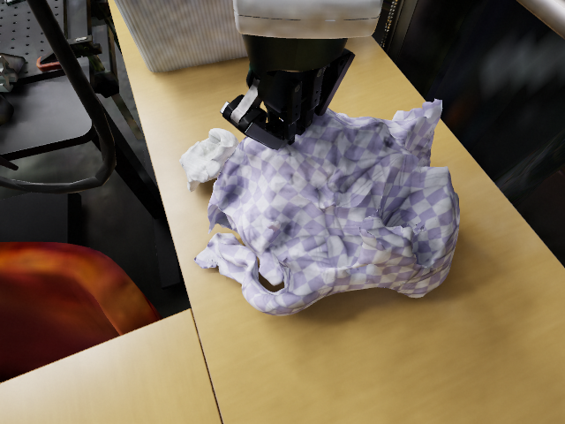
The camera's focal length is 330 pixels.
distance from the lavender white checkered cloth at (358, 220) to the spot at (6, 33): 73.8 cm.
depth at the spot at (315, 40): 20.5 cm.
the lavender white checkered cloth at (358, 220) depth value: 31.5 cm.
